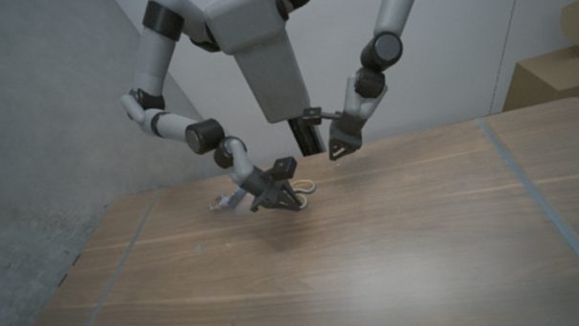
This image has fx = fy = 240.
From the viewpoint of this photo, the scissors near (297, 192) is 59 cm away.
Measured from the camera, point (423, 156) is 60 cm away.
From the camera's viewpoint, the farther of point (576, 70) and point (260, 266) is point (576, 70).
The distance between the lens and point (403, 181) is 57 cm.
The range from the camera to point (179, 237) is 71 cm.
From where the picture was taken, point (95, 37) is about 105 cm away.
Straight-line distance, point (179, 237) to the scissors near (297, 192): 40 cm.
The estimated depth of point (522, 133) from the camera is 55 cm.
